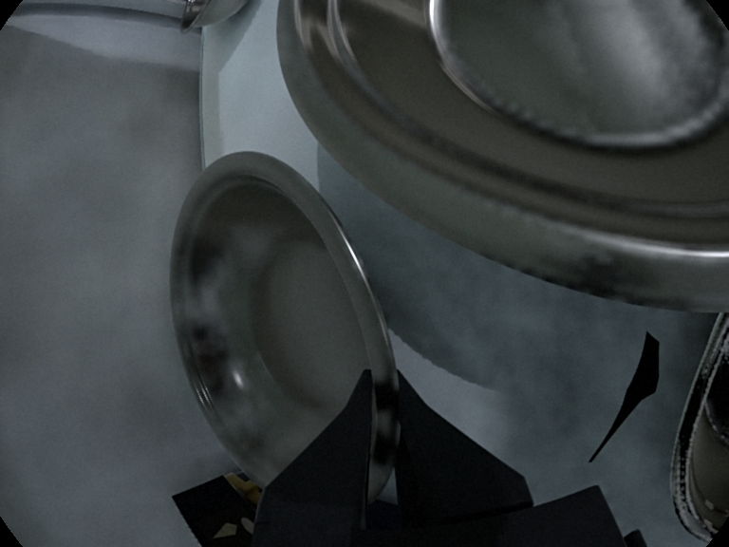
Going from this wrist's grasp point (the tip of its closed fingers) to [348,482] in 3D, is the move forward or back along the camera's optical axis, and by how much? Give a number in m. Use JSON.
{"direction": "back", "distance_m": 0.070}

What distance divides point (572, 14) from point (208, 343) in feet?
1.056

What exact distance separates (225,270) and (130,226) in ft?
0.534

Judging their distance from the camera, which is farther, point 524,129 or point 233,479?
point 233,479

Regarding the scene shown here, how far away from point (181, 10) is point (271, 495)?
25.06 inches

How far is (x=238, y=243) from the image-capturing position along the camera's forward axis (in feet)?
0.693

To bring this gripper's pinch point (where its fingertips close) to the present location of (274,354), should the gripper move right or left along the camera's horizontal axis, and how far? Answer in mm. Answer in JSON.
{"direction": "left", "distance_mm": 77}

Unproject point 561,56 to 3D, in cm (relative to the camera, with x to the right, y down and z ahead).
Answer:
(8.3, -9.1, 8.5)

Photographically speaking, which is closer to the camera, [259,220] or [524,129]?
[524,129]

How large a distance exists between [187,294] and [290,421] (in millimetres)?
130

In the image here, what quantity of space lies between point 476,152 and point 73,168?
1.298 feet

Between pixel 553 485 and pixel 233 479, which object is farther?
pixel 233 479

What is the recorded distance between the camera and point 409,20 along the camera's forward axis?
114mm

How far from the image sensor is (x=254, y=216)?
0.624ft

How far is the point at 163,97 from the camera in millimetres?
313

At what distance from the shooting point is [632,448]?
8.2cm

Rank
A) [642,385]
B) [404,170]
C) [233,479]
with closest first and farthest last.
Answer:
[642,385] → [404,170] → [233,479]

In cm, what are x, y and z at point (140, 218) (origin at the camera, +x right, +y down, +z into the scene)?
(-25.5, -6.2, 27.3)

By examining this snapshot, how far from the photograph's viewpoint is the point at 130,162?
27.1 cm

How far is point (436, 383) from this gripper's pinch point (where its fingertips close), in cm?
4.7

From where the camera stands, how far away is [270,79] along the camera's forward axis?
0.221 meters

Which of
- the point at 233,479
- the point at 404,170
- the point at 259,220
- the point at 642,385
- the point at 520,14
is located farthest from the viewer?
the point at 233,479

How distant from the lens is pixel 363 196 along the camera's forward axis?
16.9 centimetres

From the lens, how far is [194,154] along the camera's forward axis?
34.0cm

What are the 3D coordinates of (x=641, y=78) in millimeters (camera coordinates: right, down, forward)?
(109, -77, 64)

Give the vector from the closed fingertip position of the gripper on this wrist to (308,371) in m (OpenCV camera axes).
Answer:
(-0.045, 0.025, 0.082)

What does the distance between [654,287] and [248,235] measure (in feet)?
0.718
